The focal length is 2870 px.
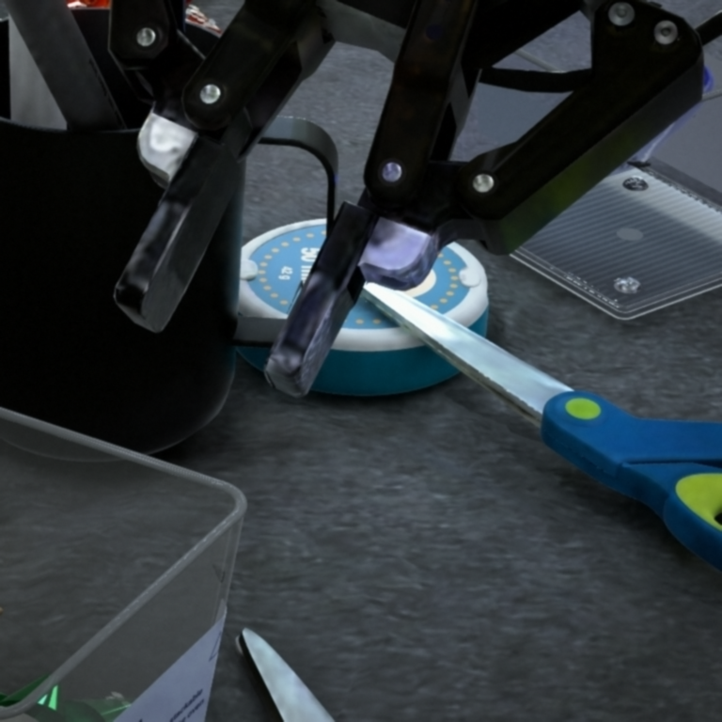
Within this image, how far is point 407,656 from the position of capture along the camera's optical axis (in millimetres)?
718

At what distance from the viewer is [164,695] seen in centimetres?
62.7

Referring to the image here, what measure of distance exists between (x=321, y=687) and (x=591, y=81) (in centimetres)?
19.0

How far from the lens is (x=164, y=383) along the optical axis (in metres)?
0.773

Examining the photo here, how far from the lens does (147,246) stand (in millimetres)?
591

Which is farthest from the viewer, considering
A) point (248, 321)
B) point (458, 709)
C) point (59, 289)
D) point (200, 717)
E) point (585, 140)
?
point (248, 321)

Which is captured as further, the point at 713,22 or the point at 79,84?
the point at 79,84

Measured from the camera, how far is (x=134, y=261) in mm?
590

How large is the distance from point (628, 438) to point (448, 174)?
0.201 m

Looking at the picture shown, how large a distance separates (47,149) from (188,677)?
0.531 feet

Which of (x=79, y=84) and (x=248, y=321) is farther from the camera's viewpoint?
(x=248, y=321)

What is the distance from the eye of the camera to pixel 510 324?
0.870m

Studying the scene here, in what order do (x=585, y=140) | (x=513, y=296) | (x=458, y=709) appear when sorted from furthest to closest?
(x=513, y=296)
(x=458, y=709)
(x=585, y=140)

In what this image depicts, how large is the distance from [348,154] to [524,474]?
0.678 feet

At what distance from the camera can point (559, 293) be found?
0.892 metres

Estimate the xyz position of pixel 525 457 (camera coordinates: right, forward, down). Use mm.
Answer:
(46, 804, 27)

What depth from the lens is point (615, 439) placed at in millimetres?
774

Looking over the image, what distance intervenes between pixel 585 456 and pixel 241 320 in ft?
0.346

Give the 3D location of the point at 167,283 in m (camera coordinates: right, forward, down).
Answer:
(-0.040, 0.598, -0.016)

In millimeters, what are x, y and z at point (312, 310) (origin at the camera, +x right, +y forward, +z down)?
(-10, 583, -10)

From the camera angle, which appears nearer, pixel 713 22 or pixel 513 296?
pixel 713 22

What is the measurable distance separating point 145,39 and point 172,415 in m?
0.199

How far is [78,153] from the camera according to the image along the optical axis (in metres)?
0.731
